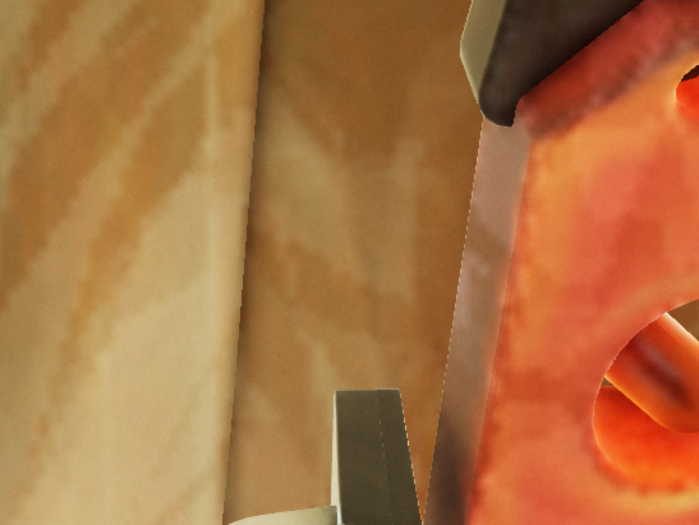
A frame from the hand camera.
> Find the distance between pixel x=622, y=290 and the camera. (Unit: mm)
Approximately 139 millimetres
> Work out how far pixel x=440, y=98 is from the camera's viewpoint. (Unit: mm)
Approximately 233 millimetres
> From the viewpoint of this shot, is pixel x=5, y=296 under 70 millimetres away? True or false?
False
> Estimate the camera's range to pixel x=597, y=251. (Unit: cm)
Approximately 13.6 centimetres
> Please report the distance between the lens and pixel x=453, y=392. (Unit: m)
Approximately 0.159 metres
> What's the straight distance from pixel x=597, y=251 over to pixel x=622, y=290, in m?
Approximately 0.006 metres
